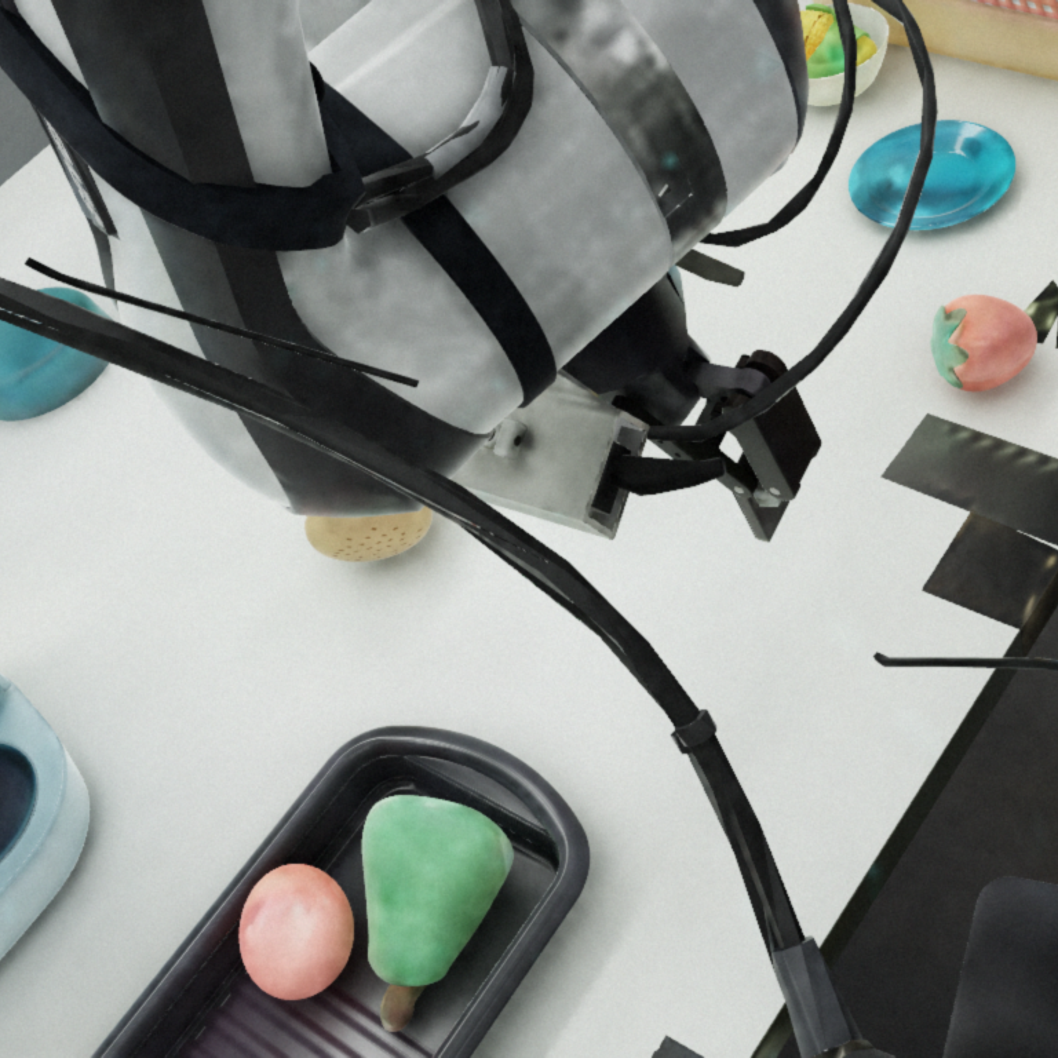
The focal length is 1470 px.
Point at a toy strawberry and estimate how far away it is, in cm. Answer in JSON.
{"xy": [974, 357], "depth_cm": 74.2}
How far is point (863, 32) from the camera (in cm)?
93.4
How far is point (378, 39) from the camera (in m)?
0.33
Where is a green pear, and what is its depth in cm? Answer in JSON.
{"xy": [451, 887], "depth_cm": 62.3}
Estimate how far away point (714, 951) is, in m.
0.63
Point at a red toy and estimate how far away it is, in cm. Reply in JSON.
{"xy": [310, 956], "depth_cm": 63.3}
